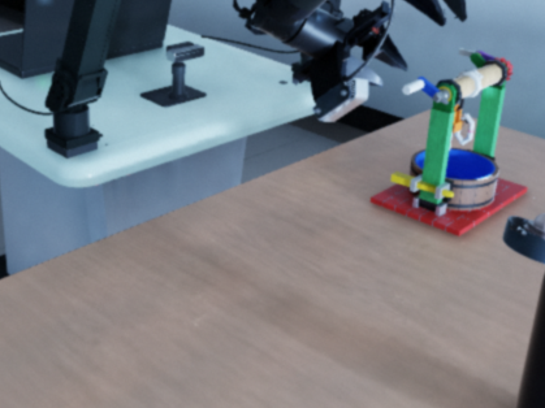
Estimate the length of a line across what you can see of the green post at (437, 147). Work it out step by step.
Actual span ≈ 14.3 cm
Endpoints: (432, 184), (446, 83)
Span in pixels = √((446 − 432)² + (184 − 83)²) = 102 px
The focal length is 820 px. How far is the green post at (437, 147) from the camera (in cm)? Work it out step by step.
Depth = focal length × actual span ÷ span in pixels = 820 × 14.3 ÷ 102 = 115.0 cm
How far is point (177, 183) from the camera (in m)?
1.68
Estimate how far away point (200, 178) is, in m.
1.72
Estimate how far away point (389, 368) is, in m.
0.85
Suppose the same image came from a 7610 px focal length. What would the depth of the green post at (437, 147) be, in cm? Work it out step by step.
Depth = focal length × actual span ÷ span in pixels = 7610 × 14.3 ÷ 102 = 1066.9 cm
